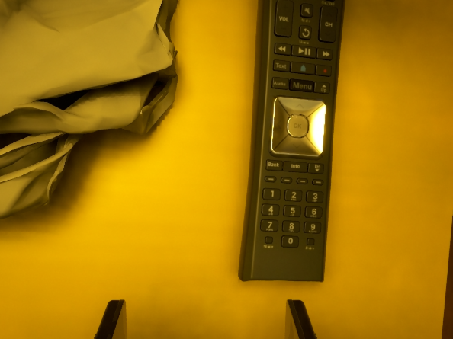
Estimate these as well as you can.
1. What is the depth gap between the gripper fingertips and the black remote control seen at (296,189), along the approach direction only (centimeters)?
11.0 cm along the approach axis.
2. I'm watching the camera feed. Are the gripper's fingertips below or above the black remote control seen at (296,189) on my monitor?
In the 2D image, the gripper's fingertips are below the black remote control seen at (296,189).
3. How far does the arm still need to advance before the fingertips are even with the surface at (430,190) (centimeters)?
15.2 cm along the approach axis.
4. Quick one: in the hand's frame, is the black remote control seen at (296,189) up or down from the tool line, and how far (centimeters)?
The gripper should go 2.2 cm up.
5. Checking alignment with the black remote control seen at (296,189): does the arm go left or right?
Right.
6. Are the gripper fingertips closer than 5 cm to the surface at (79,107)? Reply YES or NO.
NO
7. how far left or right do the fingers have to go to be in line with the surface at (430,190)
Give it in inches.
6.0 in right or so.
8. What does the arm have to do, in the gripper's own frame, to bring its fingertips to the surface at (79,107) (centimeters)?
Move 6.0 cm left, 7.6 cm up and 5.9 cm forward.
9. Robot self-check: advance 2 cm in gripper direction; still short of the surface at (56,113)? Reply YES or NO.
YES
